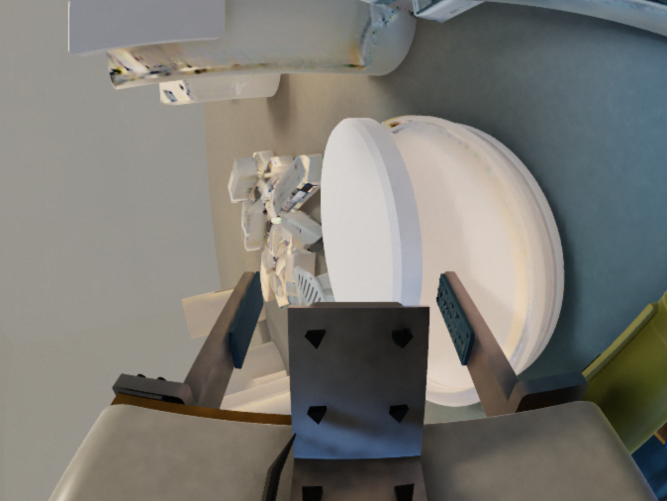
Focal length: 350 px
distance to the round white cover at pixel (366, 162) minus distance to the point at (382, 389) (mm): 128
the slotted oval disc at pixel (311, 290) depth estimate (mm): 356
extra camera distance the point at (336, 225) compared to the point at (492, 319) (mm): 101
direct distance the slotted oval disc at pixel (311, 290)–the point at (336, 225) (mm): 106
front-most of the point at (307, 409), the point at (590, 386): point at (307, 409)
camera-to-point at (331, 343) distance (mm): 65
